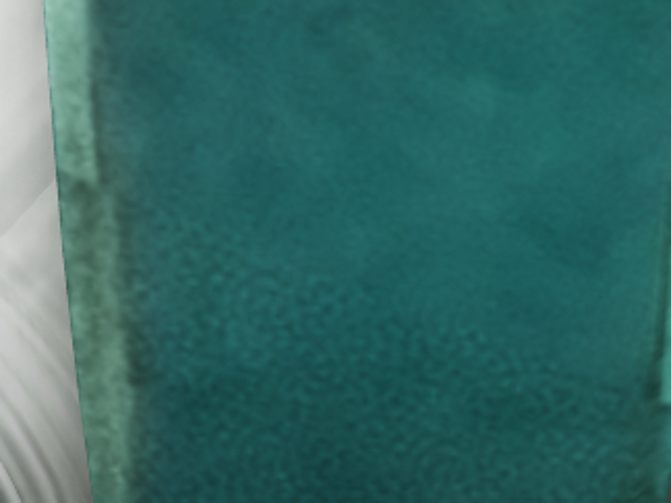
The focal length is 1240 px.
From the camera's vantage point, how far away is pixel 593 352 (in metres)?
0.155

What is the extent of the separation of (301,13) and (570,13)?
3.0 centimetres

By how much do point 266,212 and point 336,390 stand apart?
0.025 metres

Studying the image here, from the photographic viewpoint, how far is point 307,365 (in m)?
0.156

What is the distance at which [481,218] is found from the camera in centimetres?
15.0

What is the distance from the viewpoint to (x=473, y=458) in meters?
0.160

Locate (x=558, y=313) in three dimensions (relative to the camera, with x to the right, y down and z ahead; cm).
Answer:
(2.7, 0.8, 15.4)

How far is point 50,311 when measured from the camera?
174 millimetres

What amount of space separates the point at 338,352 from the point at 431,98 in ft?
0.111

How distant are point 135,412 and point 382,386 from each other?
0.105 feet

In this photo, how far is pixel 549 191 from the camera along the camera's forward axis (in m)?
0.149

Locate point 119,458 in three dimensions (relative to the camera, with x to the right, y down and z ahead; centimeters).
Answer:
(-2.8, 2.7, 16.0)

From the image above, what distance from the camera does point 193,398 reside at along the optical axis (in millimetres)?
158

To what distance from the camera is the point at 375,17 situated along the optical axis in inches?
5.60

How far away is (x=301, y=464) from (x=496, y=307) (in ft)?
0.107

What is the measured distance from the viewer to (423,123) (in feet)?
0.479

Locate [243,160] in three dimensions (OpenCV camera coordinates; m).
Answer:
(-0.011, -0.011, 0.147)
